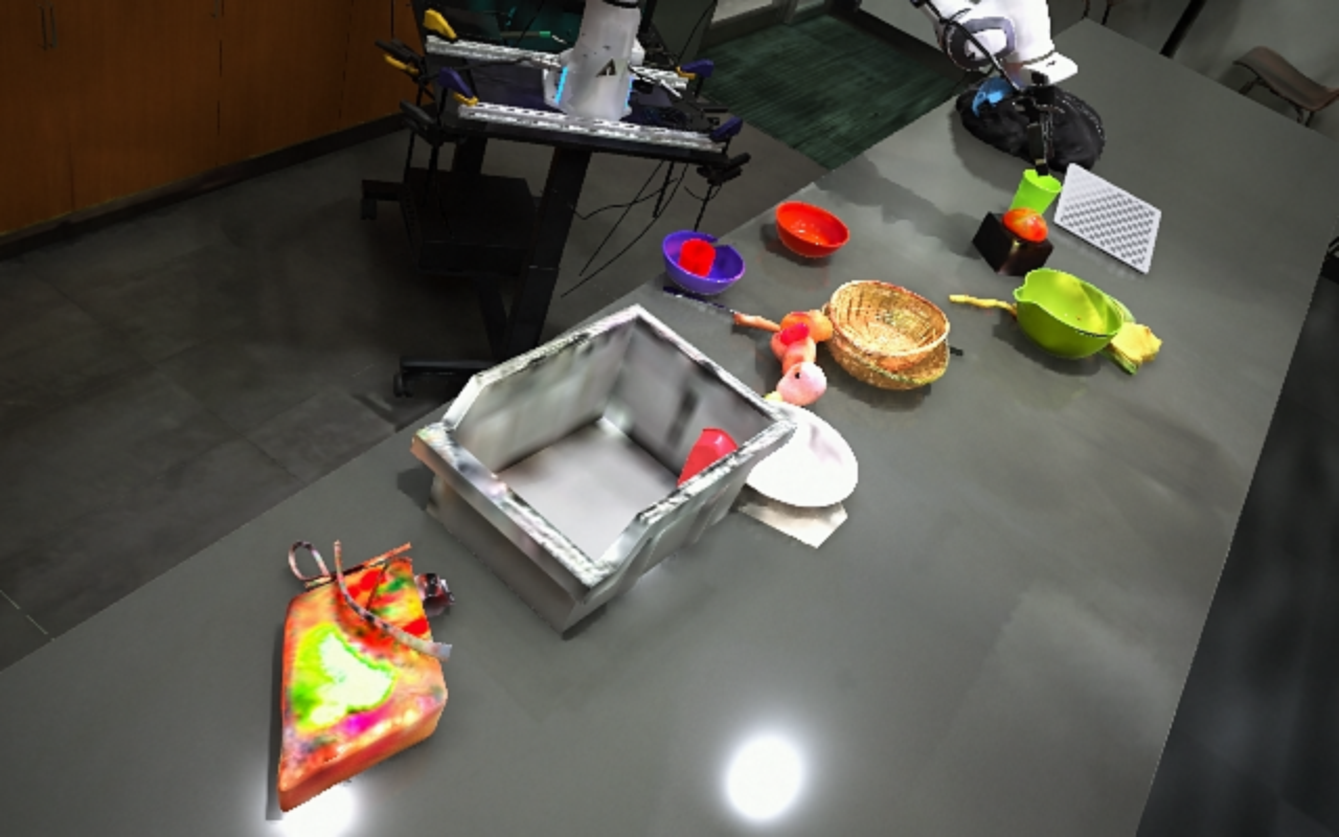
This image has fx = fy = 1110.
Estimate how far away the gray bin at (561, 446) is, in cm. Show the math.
Actual size ≈ 37.3 cm
Edge pixels: (485, 564), (690, 345)
Apparent size = sqrt((690 - 485)^2 + (564 - 345)^2) = 300 px
Distance = focal length * actual size / apparent size = 1110 * 37.3 / 300 = 138.0 cm
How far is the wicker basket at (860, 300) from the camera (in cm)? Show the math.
Actual size ≈ 17.8 cm
Edge pixels: (834, 293), (930, 350)
Apparent size = sqrt((930 - 834)^2 + (350 - 293)^2) = 112 px
Distance = focal length * actual size / apparent size = 1110 * 17.8 / 112 = 176.4 cm
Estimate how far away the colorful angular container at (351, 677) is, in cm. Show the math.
Actual size ≈ 14.6 cm
Edge pixels: (282, 675), (445, 682)
Apparent size = sqrt((445 - 282)^2 + (682 - 675)^2) = 163 px
Distance = focal length * actual size / apparent size = 1110 * 14.6 / 163 = 99.4 cm
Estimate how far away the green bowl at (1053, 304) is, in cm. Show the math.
Actual size ≈ 19.3 cm
Edge pixels: (1027, 274), (1102, 349)
Apparent size = sqrt((1102 - 1027)^2 + (349 - 274)^2) = 106 px
Distance = focal length * actual size / apparent size = 1110 * 19.3 / 106 = 202.1 cm
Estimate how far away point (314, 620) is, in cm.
106.6
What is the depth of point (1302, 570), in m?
3.357
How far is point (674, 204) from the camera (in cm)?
390.8
